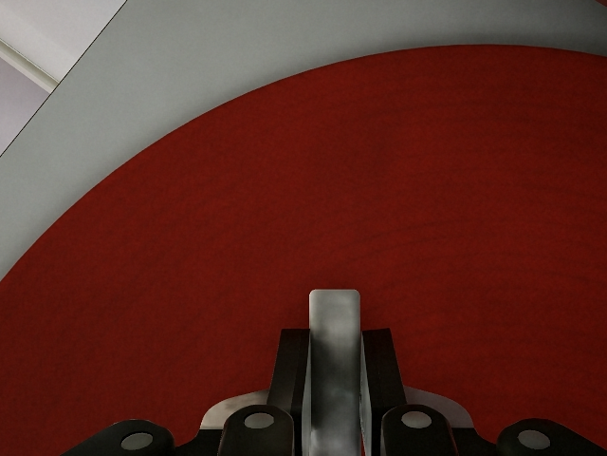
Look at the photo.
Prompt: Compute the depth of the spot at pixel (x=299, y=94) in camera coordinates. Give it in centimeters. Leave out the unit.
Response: 21.1

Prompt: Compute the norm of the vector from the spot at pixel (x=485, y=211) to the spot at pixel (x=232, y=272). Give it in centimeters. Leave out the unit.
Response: 7.8

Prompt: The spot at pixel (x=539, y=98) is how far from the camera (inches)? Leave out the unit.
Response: 8.2

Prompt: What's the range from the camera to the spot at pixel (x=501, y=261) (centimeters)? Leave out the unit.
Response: 20.2

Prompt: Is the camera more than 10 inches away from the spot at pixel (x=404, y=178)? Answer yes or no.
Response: No.

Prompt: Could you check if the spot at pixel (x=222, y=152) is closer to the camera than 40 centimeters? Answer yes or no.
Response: Yes.

